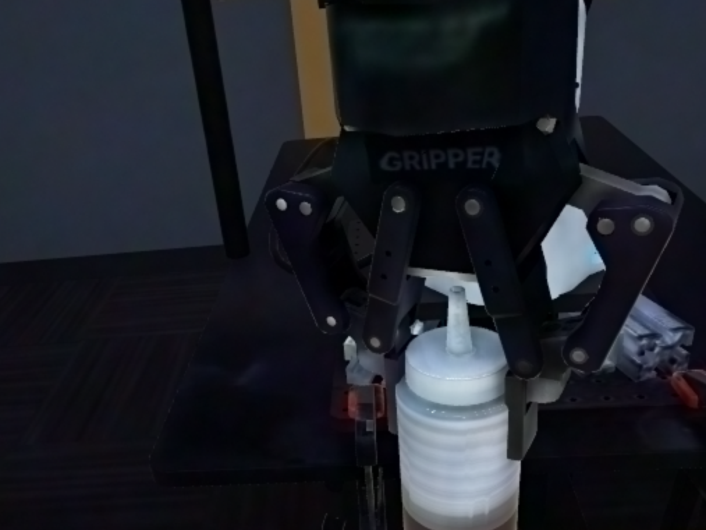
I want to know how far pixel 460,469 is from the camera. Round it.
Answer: 26 cm
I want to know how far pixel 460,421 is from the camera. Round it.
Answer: 26 cm
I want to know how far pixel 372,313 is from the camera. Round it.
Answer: 27 cm
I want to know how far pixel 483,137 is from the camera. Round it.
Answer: 23 cm
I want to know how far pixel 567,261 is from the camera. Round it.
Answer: 61 cm
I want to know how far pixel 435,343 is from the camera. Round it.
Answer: 28 cm
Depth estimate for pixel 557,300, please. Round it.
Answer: 61 cm
